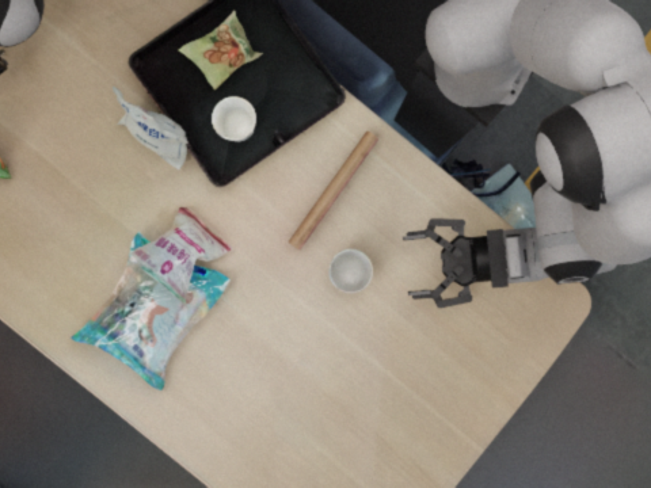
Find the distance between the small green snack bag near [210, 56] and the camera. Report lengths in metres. approximately 1.52 m
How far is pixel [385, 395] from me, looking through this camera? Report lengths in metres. approximately 1.55 m
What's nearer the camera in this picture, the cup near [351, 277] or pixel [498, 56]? pixel [498, 56]
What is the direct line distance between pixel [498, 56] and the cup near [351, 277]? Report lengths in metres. approximately 0.51 m
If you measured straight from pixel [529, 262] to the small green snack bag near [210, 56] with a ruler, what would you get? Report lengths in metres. approximately 0.65 m
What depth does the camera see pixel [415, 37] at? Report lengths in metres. approximately 2.22 m
